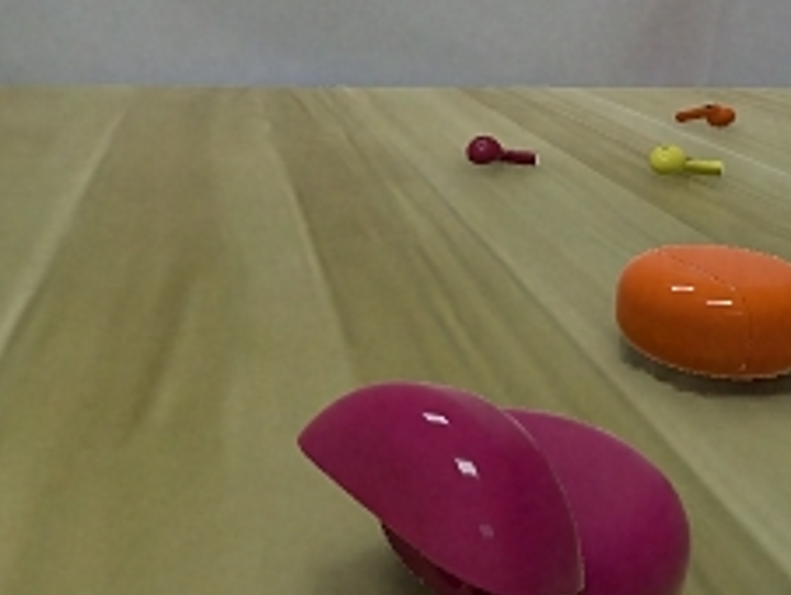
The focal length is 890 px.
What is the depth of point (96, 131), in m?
0.457
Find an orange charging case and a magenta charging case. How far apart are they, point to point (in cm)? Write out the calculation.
Orange charging case: pixel (750, 292), depth ≈ 20.0 cm
Magenta charging case: pixel (568, 586), depth ≈ 10.3 cm
Gap across the image ≈ 6.9 cm
Depth gap = 20.0 − 10.3 = 9.7 cm
Distance = √(gap across the image² + depth gap²) = √(6.9² + 9.7²) = 11.9 cm
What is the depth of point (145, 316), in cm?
23.5
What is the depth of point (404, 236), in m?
0.308
